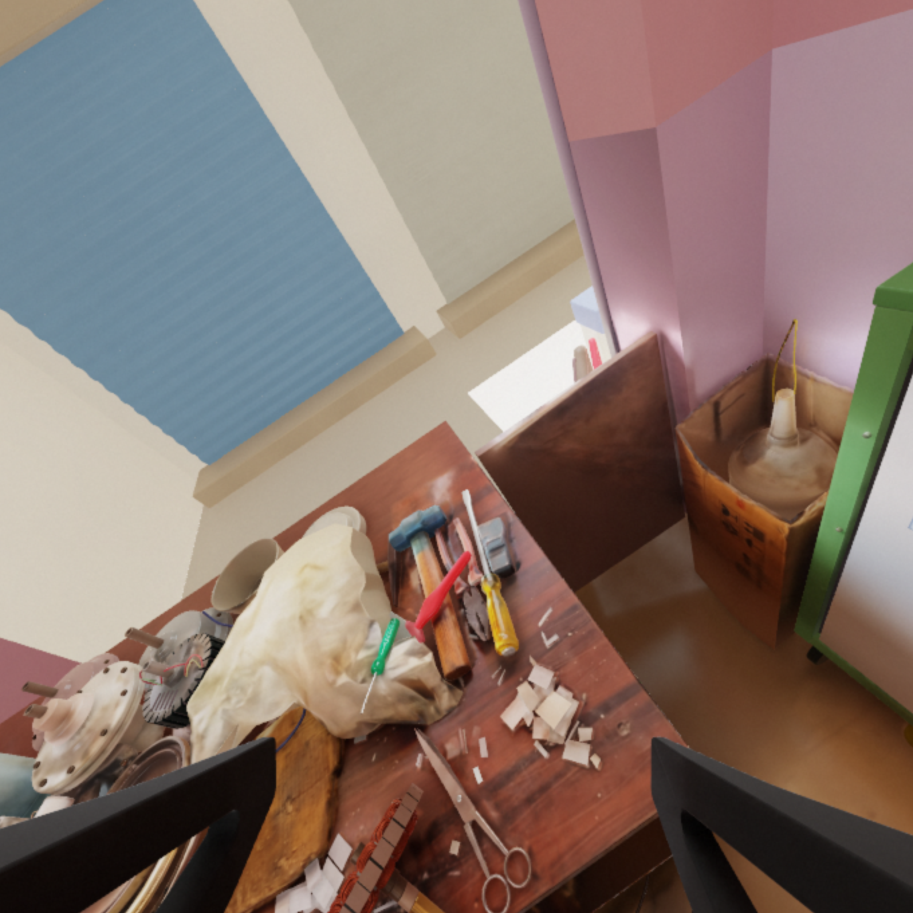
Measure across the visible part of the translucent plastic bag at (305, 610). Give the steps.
True size: about 24.7 cm
Edges: (294, 544), (326, 729)
Size in pixels = sqrt((326 - 294)^2 + (729 - 544)^2) = 188 px
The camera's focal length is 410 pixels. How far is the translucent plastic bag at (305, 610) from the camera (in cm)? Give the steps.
Distance = focal length * true size / size in pixels = 410 * 24.7 / 188 = 53.9 cm
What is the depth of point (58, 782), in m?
0.553
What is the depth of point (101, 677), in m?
0.661
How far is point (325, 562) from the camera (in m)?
0.567
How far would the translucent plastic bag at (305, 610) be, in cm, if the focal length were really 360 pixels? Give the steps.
Distance = focal length * true size / size in pixels = 360 * 24.7 / 188 = 47.3 cm
